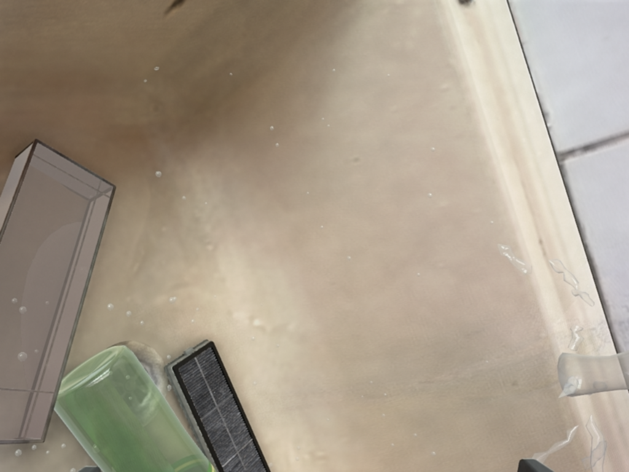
the surface at <255, 410> depth (from camera) - 48.2 centimeters
the surface at <534, 417> distance from viewpoint - 35.8 centimeters
Euclidean distance the surface at <222, 54> to the surface at <389, 277> - 22.0 centimeters
depth of the surface at <389, 277> - 39.4 centimeters
distance camera to the surface at <175, 316> - 45.2 centimeters
the surface at <271, 147> depth - 42.6 centimeters
